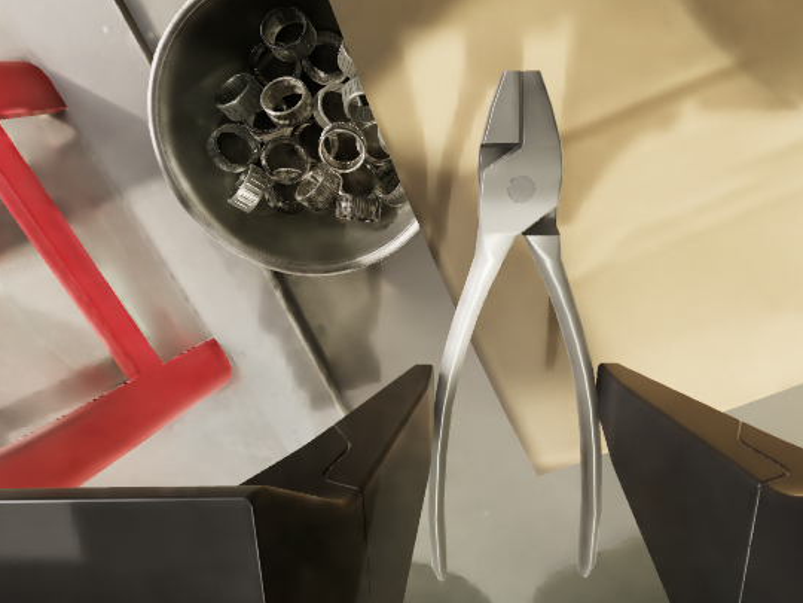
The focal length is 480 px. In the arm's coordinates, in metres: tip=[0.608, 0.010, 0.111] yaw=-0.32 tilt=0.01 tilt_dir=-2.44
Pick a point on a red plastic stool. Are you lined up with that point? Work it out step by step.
Red plastic stool: pixel (104, 435)
Spot straight below the gripper: (495, 315)
Error right in the image ≈ -0.249 m
Error up in the image ≈ -0.141 m
Image right, in the arm's axes = (cos(yaw), sin(yaw)) = (cos(-0.32), sin(-0.32)) = (0.949, -0.315)
Image up, in the arm's axes = (-sin(yaw), cos(yaw)) = (0.315, 0.949)
Move = error right × image right + error up × image up = -0.249 × (0.949, -0.315) + (-0.141) × (0.315, 0.949) = (-0.281, -0.055) m
Goal = tip + move = (0.608, 0.010) + (-0.281, -0.055) = (0.327, -0.045) m
Distance to move = √((-0.281)² + (-0.055)²) = 0.286 m
Lined up (within 0.02 m)? 0.286 ≥ 0.02, so no
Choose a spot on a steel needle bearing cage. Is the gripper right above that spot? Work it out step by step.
Steel needle bearing cage: pixel (249, 130)
Spot straight below the gripper: (495, 315)
Error right in the image ≈ -0.176 m
Error up in the image ≈ 0.055 m
Image right, in the arm's axes = (cos(yaw), sin(yaw)) = (cos(-0.32), sin(-0.32)) = (0.949, -0.315)
Image up, in the arm's axes = (-sin(yaw), cos(yaw)) = (0.315, 0.949)
Move = error right × image right + error up × image up = -0.176 × (0.949, -0.315) + 0.055 × (0.315, 0.949) = (-0.150, 0.108) m
Goal = tip + move = (0.608, 0.010) + (-0.150, 0.108) = (0.458, 0.118) m
Distance to move = √((-0.150)² + 0.108²) = 0.185 m
Lined up (within 0.02 m)? 0.185 ≥ 0.02, so no
